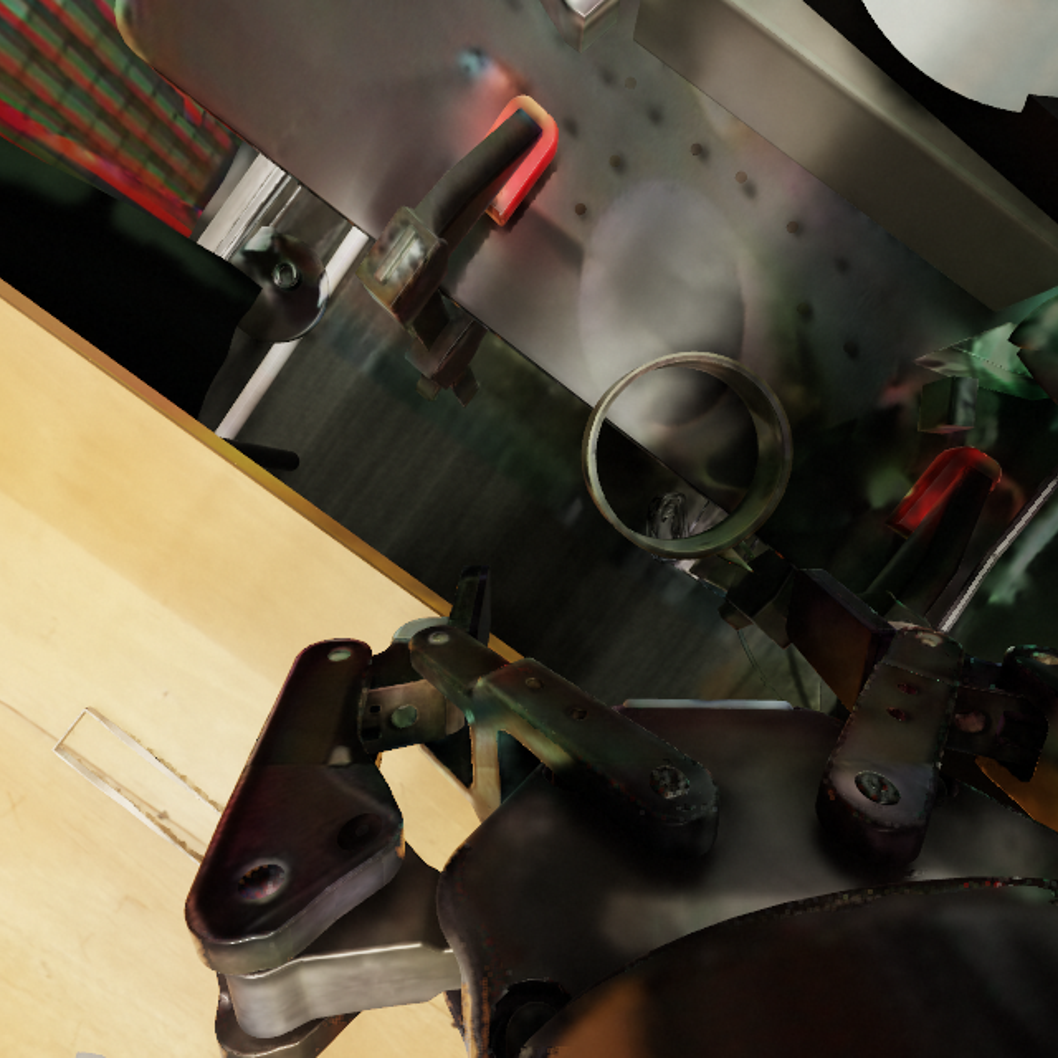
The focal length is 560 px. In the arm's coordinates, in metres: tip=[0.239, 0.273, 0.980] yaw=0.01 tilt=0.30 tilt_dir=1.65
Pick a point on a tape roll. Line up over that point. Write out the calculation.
Tape roll: pixel (723, 544)
Spot straight below the gripper: (552, 512)
Offset right in the image ~ 0.047 m
Offset up in the image ~ 0.006 m (as if seen from straight overhead; perspective puts the point's pixel below the landing spot)
Image right, in the arm's axes = (cos(yaw), sin(yaw)) = (cos(0.01), sin(0.01)) = (1.000, 0.010)
Image up, in the arm's axes = (-sin(yaw), cos(yaw)) = (-0.010, 1.000)
Move = offset right * image right + offset up * image up = 0.047 * (1.000, 0.010) + 0.006 * (-0.010, 1.000) = (0.047, 0.006) m
Goal = tip + move = (0.239, 0.273) + (0.047, 0.006) = (0.286, 0.279) m
Length of the move = sqrt(0.047**2 + 0.006**2) = 0.047 m
Lined up already (within 0.02 m)? 0.047 >= 0.02, so no
